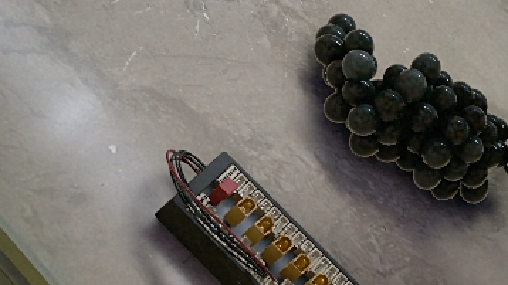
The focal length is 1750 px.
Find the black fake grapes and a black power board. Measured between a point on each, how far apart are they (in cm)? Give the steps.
Black fake grapes: pixel (443, 111), depth ≈ 111.9 cm
Black power board: pixel (249, 263), depth ≈ 98.0 cm
Difference in the image plane ≈ 14.7 cm
Depth difference = 111.9 − 98.0 = 13.9 cm
Straight-line distance = √(difference in the image plane² + depth difference²) = √(14.7² + 13.9²) = 20.2 cm
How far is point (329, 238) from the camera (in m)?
1.07
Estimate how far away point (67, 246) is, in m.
0.94
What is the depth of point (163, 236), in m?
0.99
